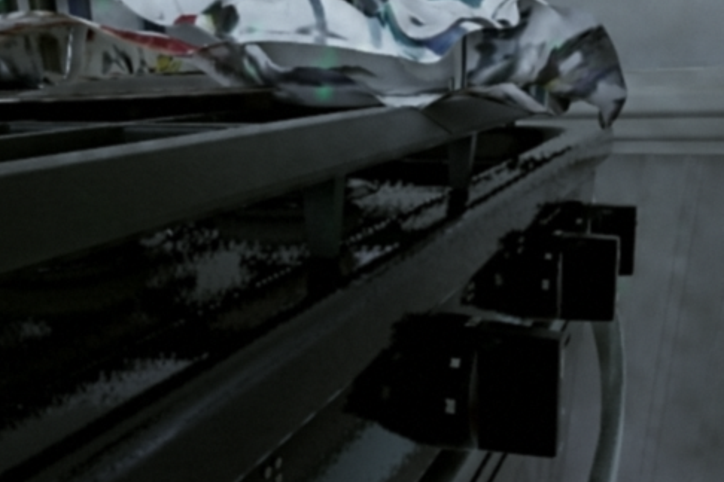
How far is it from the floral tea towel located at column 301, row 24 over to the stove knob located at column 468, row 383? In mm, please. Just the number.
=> 132
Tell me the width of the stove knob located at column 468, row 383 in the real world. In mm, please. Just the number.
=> 50
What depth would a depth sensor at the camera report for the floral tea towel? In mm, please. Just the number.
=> 212
